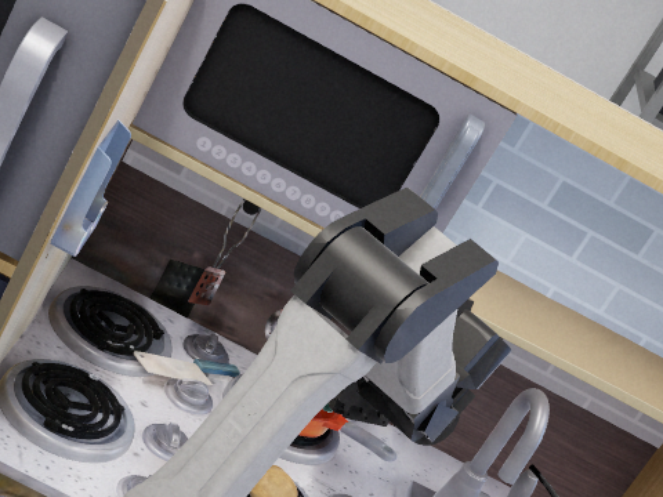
| Euclidean distance the stove knob located at [209, 343] to the tap spout located at [508, 475] | 36 centimeters |
| Euclidean distance pixel [50, 8] to the cream kitchen utensil located at [188, 369] | 52 centimeters |
| Euclidean distance pixel [87, 485] to the perforated kitchen utensil located at [216, 274] | 32 centimeters |
| Euclidean distance pixel [210, 467] to pixel [310, 72] | 49 centimeters |
| Euclidean distance pixel [303, 142] to pixel [579, 141] | 26 centimeters |
| the tap spout located at [508, 475] depth (from camera) | 150 centimeters |
